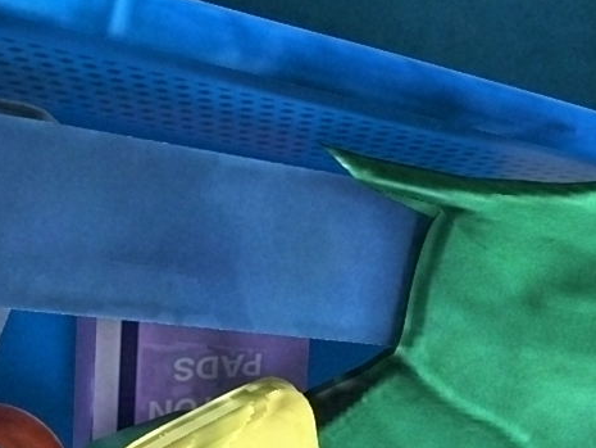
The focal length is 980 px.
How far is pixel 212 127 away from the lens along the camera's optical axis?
1.055ft

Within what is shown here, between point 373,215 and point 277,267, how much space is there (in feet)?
0.119

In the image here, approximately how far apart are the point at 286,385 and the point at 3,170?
0.103m

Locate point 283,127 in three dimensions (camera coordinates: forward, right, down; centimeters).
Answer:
(31.8, -0.5, -3.1)

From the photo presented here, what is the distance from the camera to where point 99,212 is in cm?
26.7

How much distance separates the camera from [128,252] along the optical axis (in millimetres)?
272

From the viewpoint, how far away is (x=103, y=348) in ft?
1.026

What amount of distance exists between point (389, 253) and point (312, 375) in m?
0.085

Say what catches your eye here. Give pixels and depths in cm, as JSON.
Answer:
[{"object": "blue box", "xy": [145, 213], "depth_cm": 27.3}]

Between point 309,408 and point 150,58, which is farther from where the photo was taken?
point 309,408

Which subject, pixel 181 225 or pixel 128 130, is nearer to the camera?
pixel 181 225

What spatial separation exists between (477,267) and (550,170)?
52mm

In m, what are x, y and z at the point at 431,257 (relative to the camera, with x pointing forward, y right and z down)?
(0.310, 0.042, 0.010)

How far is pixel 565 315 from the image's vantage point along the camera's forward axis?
1.077ft

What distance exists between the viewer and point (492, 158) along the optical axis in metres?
0.336

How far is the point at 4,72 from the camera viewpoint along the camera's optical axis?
27.9 centimetres

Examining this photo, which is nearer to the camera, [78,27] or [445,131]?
[78,27]

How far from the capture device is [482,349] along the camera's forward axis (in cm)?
31.9
